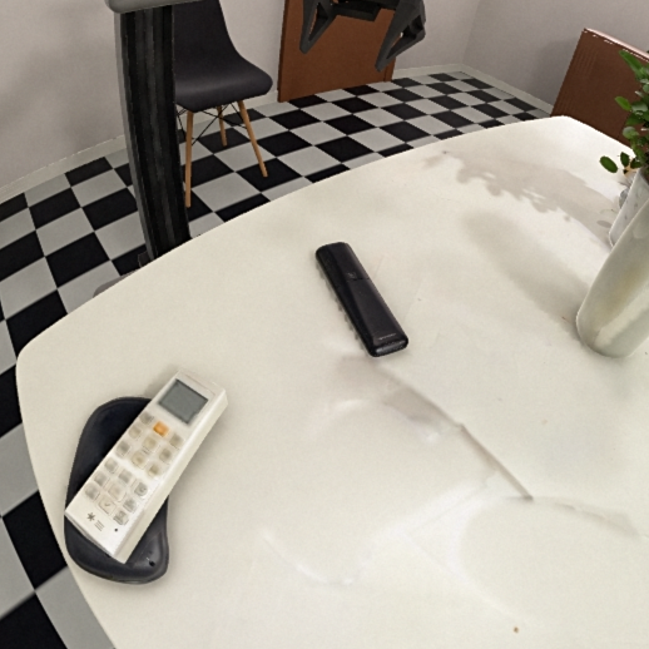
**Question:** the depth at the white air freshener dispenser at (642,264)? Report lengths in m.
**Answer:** About 0.304 metres.

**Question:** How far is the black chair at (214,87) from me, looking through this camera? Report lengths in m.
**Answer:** Around 1.516 metres.

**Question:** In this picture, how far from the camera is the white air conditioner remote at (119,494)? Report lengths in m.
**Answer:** Depth: 0.252 metres.

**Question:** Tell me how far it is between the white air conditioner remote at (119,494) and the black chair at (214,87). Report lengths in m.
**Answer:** Roughly 1.629 metres in a straight line.

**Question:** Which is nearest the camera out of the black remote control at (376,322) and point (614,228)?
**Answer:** Going with the black remote control at (376,322).

